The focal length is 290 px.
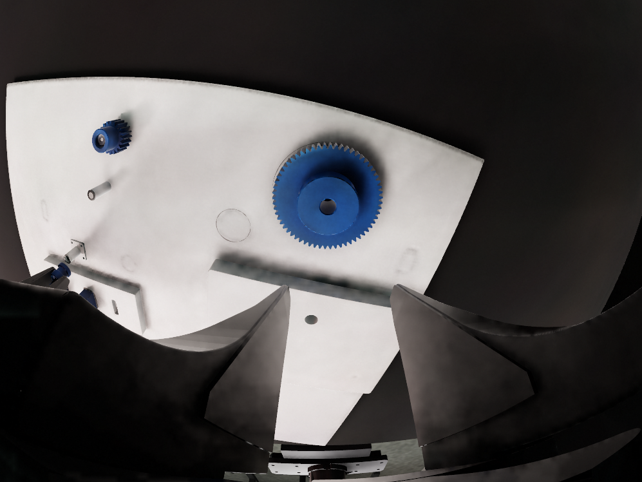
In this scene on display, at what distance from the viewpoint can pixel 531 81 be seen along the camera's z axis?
0.138 meters

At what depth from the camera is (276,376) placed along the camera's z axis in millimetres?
94

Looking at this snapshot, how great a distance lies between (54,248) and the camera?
0.612 feet

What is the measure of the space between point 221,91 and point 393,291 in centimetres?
13.9

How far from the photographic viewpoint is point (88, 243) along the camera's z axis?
0.184m

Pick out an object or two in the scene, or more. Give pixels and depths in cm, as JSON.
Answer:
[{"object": "large blue gear", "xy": [346, 220], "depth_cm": 15.4}]

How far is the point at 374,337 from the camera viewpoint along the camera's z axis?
0.205 metres

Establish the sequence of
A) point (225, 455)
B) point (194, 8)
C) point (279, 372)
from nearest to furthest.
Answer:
point (225, 455)
point (279, 372)
point (194, 8)

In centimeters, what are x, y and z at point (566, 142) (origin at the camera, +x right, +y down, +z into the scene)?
(18.8, -7.5, 15.6)

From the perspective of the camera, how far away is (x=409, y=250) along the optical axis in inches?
7.33

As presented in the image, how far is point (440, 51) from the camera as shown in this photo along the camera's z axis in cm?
13.6

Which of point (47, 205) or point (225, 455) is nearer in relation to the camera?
point (225, 455)

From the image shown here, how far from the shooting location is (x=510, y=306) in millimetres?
226

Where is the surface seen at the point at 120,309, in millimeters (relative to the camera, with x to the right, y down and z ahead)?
(-174, 59, 204)

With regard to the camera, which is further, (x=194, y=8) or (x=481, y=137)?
(x=481, y=137)

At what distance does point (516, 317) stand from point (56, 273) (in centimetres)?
41.0

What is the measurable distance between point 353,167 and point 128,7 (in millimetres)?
185

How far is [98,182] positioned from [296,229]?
0.491 ft
